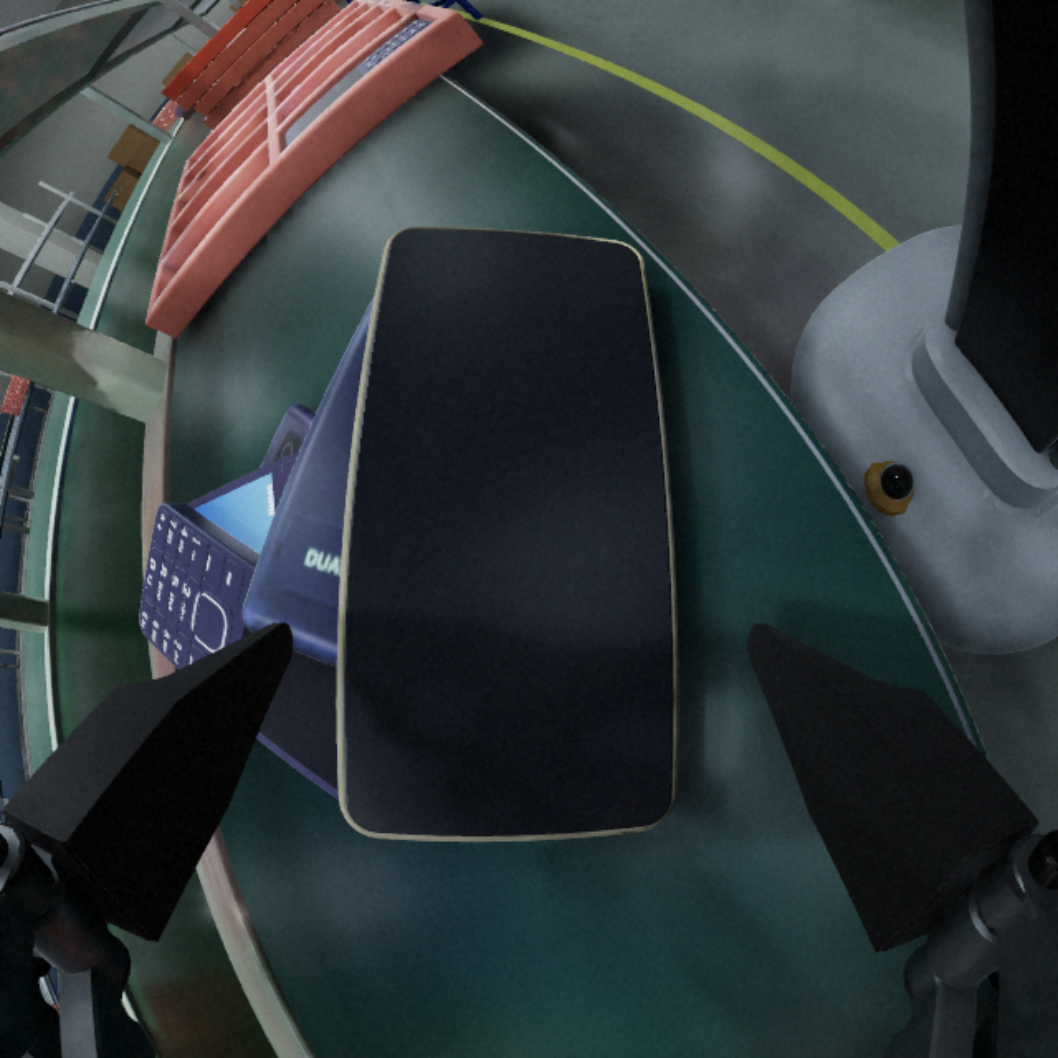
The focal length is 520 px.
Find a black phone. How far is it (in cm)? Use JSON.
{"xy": [475, 658], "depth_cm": 9.7}
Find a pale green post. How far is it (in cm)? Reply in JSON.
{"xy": [61, 346], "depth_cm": 23.0}
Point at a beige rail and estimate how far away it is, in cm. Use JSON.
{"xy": [265, 996], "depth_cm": 15.3}
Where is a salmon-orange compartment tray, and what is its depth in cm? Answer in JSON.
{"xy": [215, 187], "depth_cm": 34.1}
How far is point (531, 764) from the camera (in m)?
0.094
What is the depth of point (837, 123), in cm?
81.8
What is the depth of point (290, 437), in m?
0.184
